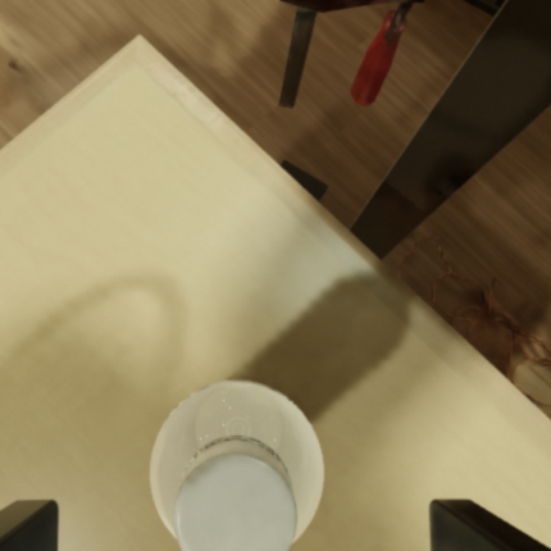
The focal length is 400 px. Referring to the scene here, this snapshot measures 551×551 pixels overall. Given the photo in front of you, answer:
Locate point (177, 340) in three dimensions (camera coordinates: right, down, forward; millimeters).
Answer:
(-77, 51, 299)

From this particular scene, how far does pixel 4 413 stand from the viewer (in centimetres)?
27.2

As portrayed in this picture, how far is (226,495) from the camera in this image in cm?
8.7

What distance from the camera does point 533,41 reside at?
0.39 m

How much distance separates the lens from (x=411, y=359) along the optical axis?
12.28 inches

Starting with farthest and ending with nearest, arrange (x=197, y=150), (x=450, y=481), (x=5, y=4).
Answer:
(x=5, y=4) > (x=197, y=150) > (x=450, y=481)

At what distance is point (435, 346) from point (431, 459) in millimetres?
85

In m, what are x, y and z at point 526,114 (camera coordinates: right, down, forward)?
(0.245, -0.155, 0.448)

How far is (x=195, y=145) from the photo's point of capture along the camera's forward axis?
346mm

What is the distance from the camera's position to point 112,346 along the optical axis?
11.55 inches

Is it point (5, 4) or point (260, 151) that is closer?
point (260, 151)

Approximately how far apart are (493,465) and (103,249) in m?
0.34

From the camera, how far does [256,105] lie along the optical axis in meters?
1.27

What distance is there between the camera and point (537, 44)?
393mm

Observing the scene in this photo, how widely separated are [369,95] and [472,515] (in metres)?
0.39

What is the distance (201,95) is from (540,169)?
1244mm

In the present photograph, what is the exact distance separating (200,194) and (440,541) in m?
0.30

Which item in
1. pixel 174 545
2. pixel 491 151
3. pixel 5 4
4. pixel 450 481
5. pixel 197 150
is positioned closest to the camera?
pixel 174 545

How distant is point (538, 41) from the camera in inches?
15.40

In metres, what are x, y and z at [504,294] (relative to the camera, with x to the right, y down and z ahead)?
(0.625, 0.060, 1.171)

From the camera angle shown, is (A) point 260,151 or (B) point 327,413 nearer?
(B) point 327,413

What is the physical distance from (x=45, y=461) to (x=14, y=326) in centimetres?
10.7

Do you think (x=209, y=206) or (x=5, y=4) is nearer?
(x=209, y=206)
